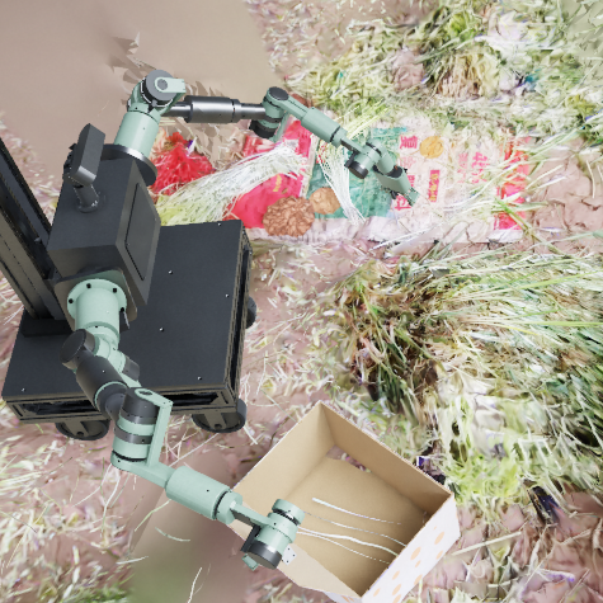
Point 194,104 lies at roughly 2.68 m from the camera.
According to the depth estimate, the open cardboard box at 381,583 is 2.20 m from the camera.
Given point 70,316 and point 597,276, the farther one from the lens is point 597,276.
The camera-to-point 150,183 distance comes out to 2.55 m.
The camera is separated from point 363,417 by 2.67 m.
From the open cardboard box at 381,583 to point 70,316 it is 0.92 m.
